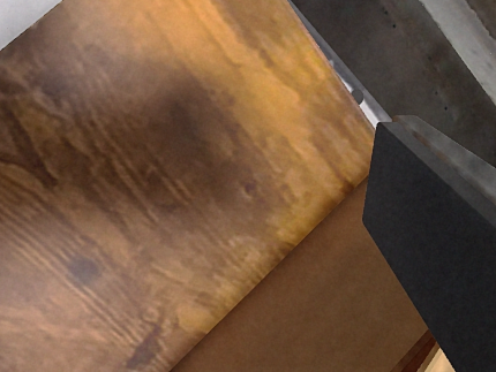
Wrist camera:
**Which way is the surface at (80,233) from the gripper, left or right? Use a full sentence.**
Measured against the claw, the surface at (80,233) lies left.

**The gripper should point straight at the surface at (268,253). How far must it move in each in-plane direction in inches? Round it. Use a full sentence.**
Along its own axes, the gripper should go toward the surface at (268,253) by 1 in to the right and 4 in down.

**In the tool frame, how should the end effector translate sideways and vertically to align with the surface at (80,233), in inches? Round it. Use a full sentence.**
To line the gripper up with the surface at (80,233) in its own frame, it should move 2 in to the left and 3 in down.

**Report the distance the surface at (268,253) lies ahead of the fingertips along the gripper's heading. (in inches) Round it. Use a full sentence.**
The remaining forward travel before the fingers are even with the surface at (268,253) is 5 in.

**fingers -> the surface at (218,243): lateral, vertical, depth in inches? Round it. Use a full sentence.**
For the tool tip to get to the surface at (218,243), move it 1 in to the right, 3 in down and 4 in forward.

